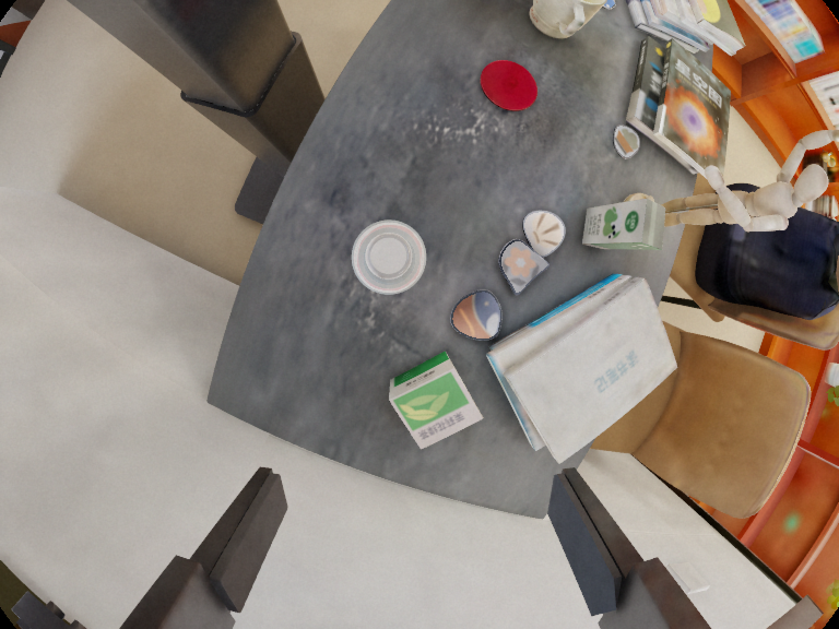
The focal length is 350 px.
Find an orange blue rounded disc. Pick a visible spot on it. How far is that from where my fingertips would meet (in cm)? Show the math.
Where the fingertips would meet: pixel (416, 499), depth ≈ 9.2 cm
Orange blue rounded disc: pixel (486, 310), depth ≈ 45.7 cm
Forward = object depth - fingertip depth = 45.7 - 9.2 = 36.5 cm
Right of the fingertips ≈ 8.9 cm
Down from the fingertips ≈ -5.8 cm
Straight-line distance = sqrt(forward^2 + right^2 + down^2) = sqrt(36.5^2 + 8.9^2 + (-5.8)^2) = 38.0 cm
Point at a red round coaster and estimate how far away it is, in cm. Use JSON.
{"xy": [515, 81], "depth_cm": 41.5}
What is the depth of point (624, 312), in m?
0.398
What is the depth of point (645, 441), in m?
0.838
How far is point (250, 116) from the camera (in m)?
0.409
